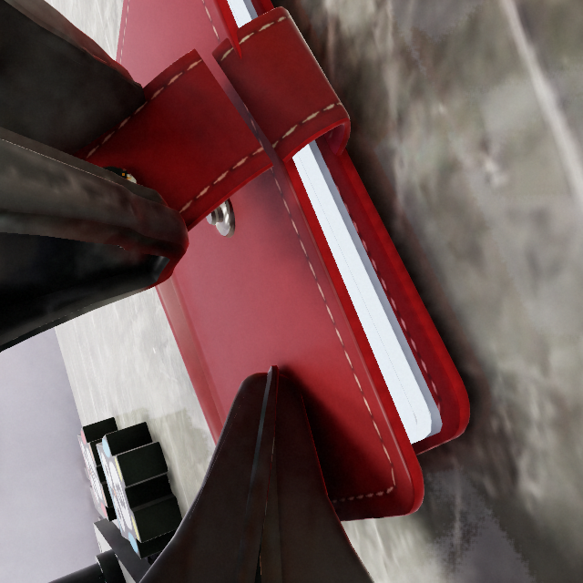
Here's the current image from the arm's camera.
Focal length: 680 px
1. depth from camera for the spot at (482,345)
I'd say 83 millimetres.
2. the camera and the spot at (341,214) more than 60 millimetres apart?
Yes.
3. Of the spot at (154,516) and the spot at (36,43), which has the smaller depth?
The spot at (36,43), it seems.
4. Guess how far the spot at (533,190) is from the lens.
Depth: 70 millimetres.
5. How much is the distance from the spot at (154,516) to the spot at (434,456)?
206 millimetres or so.
